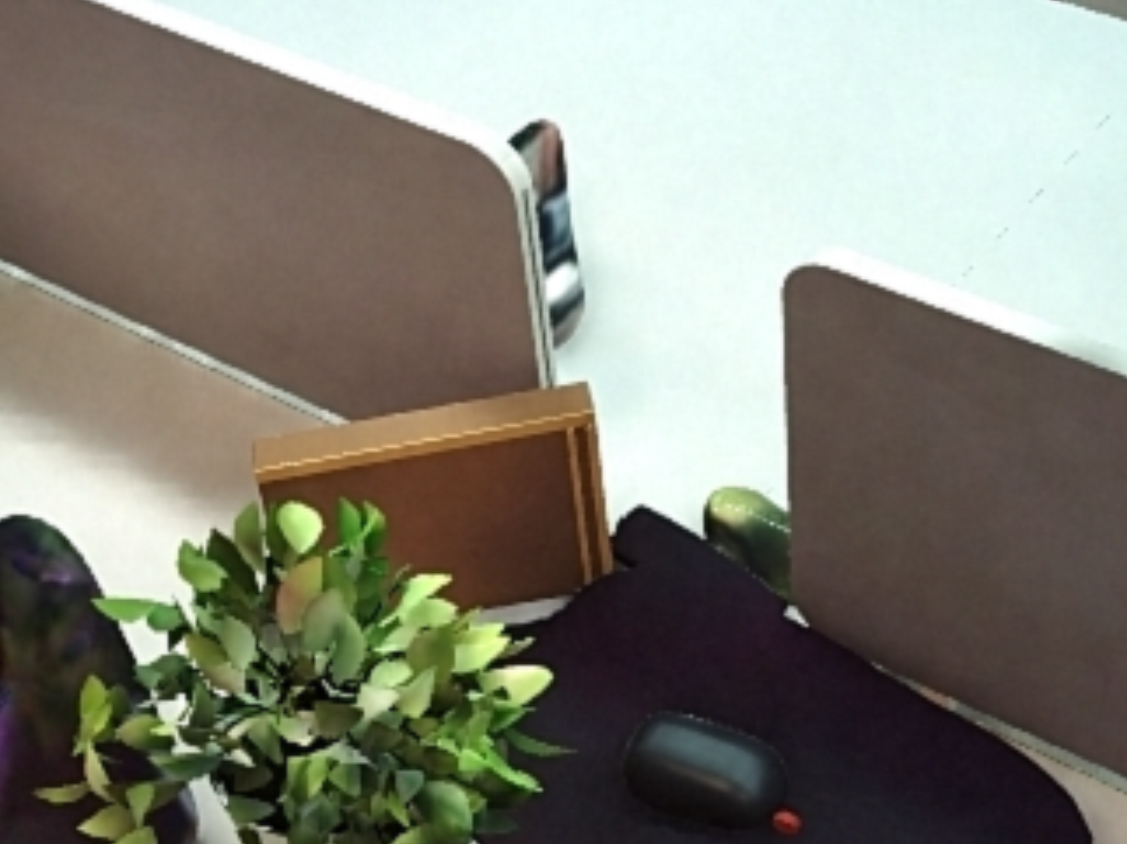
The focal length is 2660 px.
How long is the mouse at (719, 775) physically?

0.10 meters

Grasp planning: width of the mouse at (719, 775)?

0.06 meters

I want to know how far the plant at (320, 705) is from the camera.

1.48 meters

